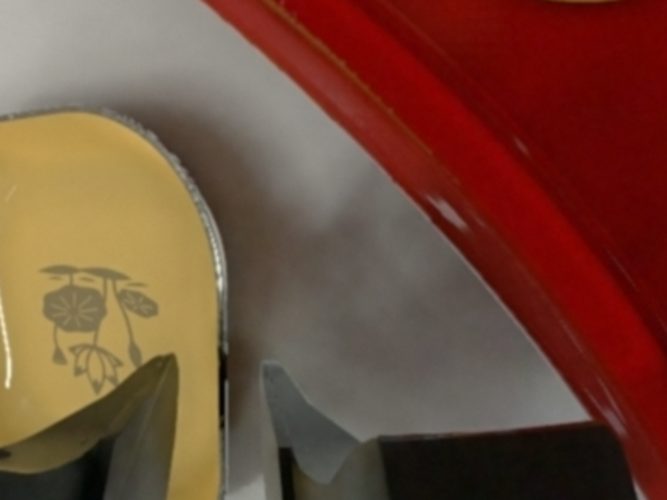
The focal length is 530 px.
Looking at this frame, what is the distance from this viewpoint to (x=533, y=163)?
0.414 feet

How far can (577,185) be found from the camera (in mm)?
125

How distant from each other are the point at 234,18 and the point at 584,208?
98 mm

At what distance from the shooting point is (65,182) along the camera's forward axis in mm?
165

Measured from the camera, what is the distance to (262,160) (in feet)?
0.490

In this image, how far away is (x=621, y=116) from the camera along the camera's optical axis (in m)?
0.119

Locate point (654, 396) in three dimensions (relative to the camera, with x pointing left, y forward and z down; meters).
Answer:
(-0.054, 0.076, 0.022)

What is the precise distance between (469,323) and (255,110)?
8.3 centimetres

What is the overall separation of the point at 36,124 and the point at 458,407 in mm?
145

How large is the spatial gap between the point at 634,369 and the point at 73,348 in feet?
0.588

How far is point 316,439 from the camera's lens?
83 millimetres

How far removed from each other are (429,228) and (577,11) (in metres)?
0.070

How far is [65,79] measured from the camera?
163mm

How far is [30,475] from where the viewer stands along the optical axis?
0.163 feet

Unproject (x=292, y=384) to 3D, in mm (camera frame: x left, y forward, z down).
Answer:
(9, 114, 29)

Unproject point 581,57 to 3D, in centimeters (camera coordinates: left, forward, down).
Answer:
(-6.3, 11.9, -4.9)

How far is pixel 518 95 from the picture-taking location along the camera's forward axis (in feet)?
0.411

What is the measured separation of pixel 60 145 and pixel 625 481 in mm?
164
